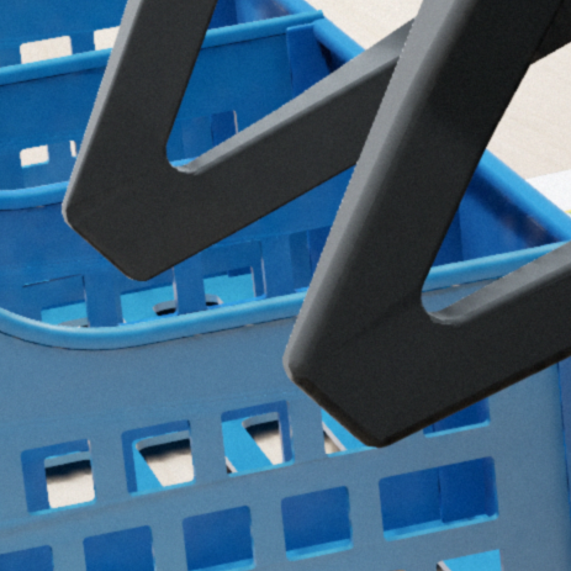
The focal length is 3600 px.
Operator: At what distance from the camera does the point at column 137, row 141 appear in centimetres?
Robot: Looks like 46.7 cm.
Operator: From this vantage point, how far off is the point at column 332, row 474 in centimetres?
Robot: The point at column 332, row 474 sits about 62.2 cm away.
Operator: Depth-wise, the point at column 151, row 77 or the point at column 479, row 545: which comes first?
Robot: the point at column 151, row 77
